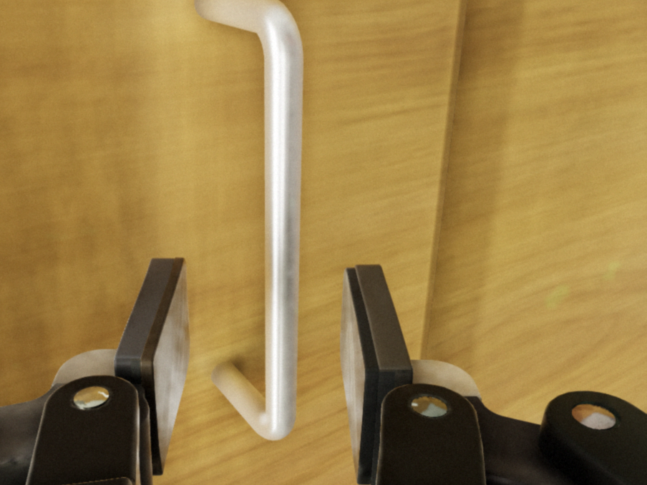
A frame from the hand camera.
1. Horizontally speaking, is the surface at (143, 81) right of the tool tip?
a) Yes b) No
b)
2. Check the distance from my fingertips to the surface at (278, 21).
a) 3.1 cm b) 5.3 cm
b)
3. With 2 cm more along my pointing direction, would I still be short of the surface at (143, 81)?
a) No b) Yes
b)
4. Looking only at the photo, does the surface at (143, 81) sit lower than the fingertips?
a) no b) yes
a)
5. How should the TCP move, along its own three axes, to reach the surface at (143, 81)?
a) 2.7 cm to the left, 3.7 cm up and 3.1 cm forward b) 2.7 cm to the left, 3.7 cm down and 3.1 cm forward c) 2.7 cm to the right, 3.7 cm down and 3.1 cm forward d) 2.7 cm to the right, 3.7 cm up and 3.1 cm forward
a)
